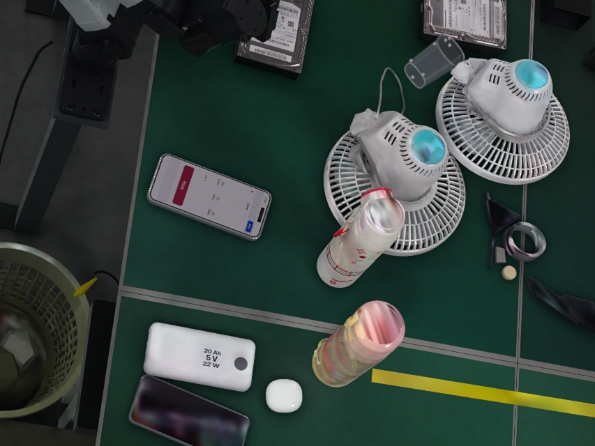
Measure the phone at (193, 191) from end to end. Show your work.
Actual size ≈ 17.4 cm
Opposite edges: (153, 176), (265, 218)
Apparent size = sqrt((265 - 153)^2 + (218 - 176)^2) = 120 px
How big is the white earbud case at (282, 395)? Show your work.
Actual size ≈ 5.2 cm
Opposite edges: (265, 395), (302, 395)
Apparent size = 302 - 265 = 37 px
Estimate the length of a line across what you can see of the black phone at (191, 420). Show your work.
Actual size ≈ 16.4 cm
Opposite edges: (134, 396), (244, 443)
Apparent size = sqrt((244 - 134)^2 + (443 - 396)^2) = 120 px
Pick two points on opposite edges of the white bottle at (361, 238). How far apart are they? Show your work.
Actual size ≈ 6.8 cm
Opposite edges: (342, 225), (382, 253)
Apparent size = sqrt((382 - 342)^2 + (253 - 225)^2) = 49 px
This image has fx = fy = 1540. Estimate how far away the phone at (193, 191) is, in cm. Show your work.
Distance from the camera = focal length * actual size / apparent size = 1540 * 17.4 / 120 = 223.3 cm
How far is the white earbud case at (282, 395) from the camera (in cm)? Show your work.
Distance from the camera = focal length * actual size / apparent size = 1540 * 5.2 / 37 = 216.4 cm
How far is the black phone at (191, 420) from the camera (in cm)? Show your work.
Distance from the camera = focal length * actual size / apparent size = 1540 * 16.4 / 120 = 210.5 cm
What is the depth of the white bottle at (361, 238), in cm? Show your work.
Distance from the camera = focal length * actual size / apparent size = 1540 * 6.8 / 49 = 213.7 cm
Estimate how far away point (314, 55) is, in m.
2.381
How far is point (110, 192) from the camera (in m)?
2.987
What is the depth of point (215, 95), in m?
2.301
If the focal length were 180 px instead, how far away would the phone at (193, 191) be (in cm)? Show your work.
Distance from the camera = focal length * actual size / apparent size = 180 * 17.4 / 120 = 26.1 cm
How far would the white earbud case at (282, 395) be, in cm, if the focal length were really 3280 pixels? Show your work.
Distance from the camera = focal length * actual size / apparent size = 3280 * 5.2 / 37 = 461.0 cm
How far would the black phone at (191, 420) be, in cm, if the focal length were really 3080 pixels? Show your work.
Distance from the camera = focal length * actual size / apparent size = 3080 * 16.4 / 120 = 420.9 cm
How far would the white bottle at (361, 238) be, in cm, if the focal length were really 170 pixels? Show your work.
Distance from the camera = focal length * actual size / apparent size = 170 * 6.8 / 49 = 23.6 cm
